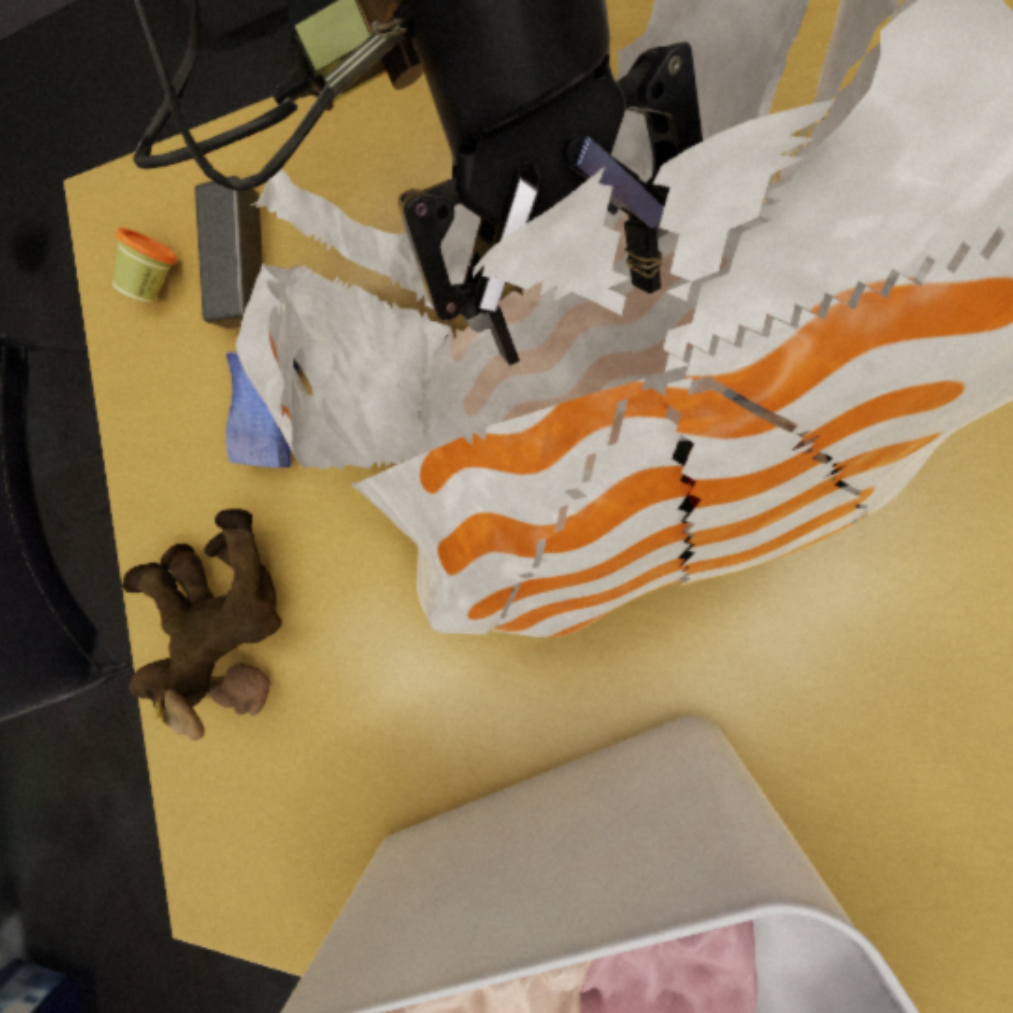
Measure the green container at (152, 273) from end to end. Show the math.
Real span: about 4.9 cm
Opposite edges: (125, 297), (144, 254)
Apparent span = sqrt((144 - 125)^2 + (297 - 254)^2) = 47 px
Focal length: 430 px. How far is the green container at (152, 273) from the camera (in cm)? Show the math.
Depth = focal length * real span / apparent span = 430 * 4.9 / 47 = 44.8 cm
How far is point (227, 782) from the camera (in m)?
0.499
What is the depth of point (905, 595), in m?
0.303
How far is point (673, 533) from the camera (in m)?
0.205
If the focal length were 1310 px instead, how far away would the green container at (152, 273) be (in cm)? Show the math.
Depth = focal length * real span / apparent span = 1310 * 4.9 / 47 = 136.6 cm
